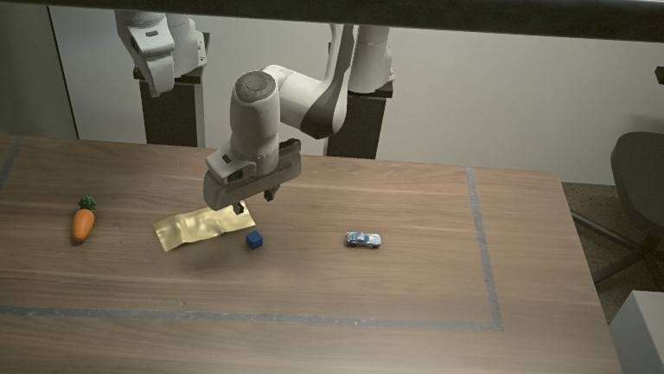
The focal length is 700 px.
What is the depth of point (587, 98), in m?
2.636
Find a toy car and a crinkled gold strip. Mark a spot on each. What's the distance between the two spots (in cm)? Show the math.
Toy car: pixel (350, 236), depth ≈ 146.0 cm
Crinkled gold strip: pixel (195, 225), depth ≈ 146.2 cm
Difference across the image ≈ 32.5 cm
Depth difference = 146.2 − 146.0 = 0.2 cm
Distance = √(difference across the image² + depth difference²) = √(32.5² + 0.2²) = 32.5 cm
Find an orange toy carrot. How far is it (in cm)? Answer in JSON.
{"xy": [81, 219], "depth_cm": 140.1}
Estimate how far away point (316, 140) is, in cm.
279.3
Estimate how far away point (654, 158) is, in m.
2.373
